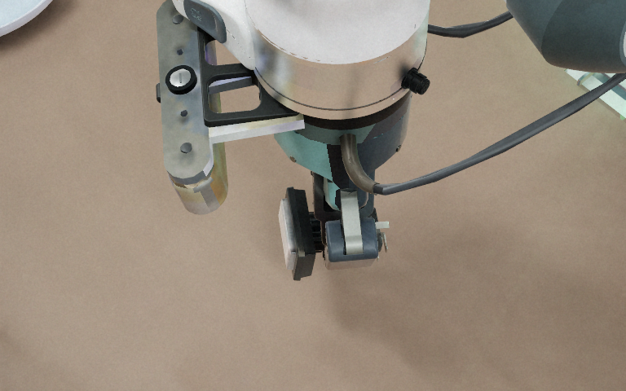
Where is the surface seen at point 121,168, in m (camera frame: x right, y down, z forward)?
(-0.138, -0.020, 0.851)

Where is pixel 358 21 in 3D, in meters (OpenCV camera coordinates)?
(0.020, -0.076, 0.519)

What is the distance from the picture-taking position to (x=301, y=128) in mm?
592

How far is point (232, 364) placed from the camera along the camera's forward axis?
770 millimetres

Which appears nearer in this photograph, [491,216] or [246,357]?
[246,357]

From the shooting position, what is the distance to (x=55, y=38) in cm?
91.4

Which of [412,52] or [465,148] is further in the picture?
[465,148]

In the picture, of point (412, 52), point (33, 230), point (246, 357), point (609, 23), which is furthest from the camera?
point (33, 230)

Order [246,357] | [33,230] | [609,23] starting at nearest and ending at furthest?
1. [609,23]
2. [246,357]
3. [33,230]

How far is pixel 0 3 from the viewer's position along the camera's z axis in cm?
92.6

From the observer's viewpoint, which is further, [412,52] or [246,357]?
[246,357]

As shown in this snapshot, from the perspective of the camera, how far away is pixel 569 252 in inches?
32.06

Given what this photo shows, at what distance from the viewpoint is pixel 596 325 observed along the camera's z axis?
785mm

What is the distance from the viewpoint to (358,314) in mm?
789

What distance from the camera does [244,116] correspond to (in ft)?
1.920

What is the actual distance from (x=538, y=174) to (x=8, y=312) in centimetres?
38.0

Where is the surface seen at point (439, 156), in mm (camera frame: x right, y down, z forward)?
(91, -28, 856)

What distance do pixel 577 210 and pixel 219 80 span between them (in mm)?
334

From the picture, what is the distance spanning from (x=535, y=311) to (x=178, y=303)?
0.782 ft

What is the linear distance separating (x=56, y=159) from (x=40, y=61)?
0.303ft

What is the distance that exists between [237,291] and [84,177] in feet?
0.475

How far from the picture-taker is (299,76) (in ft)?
1.804

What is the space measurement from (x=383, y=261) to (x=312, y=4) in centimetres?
33.3
